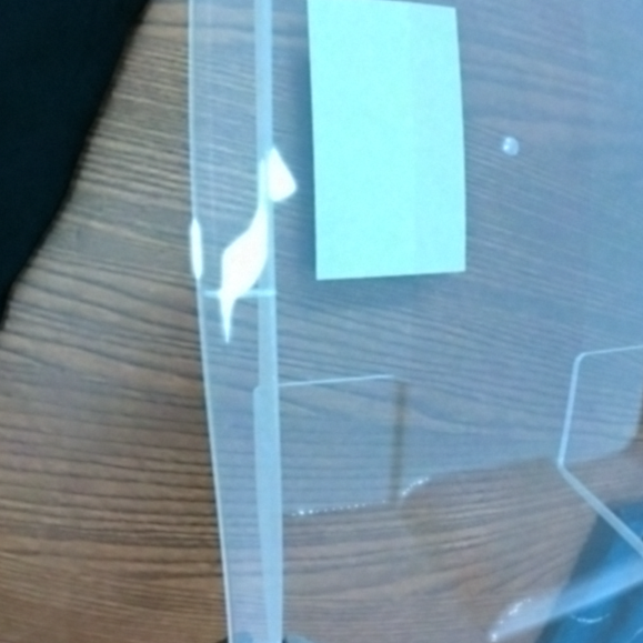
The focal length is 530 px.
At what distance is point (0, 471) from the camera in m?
0.231

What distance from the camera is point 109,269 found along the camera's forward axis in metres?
0.223

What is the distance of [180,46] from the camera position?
0.208 metres

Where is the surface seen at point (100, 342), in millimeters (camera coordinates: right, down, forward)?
(-102, 11, 230)

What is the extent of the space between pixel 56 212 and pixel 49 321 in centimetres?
5.2

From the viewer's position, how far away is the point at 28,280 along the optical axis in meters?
0.215

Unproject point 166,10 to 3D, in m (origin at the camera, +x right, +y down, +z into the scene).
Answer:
(-0.069, -0.141, 0.203)

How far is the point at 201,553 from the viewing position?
0.871ft

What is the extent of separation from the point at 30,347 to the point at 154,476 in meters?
0.089

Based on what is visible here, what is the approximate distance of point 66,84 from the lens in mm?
177

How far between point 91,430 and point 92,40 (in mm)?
179

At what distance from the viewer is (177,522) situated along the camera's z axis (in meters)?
0.258

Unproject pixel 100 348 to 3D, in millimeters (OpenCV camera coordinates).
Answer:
(-102, 14, 230)

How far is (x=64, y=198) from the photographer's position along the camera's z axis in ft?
0.695

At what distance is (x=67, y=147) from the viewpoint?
7.46 inches

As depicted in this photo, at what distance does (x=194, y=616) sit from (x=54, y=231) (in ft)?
0.757
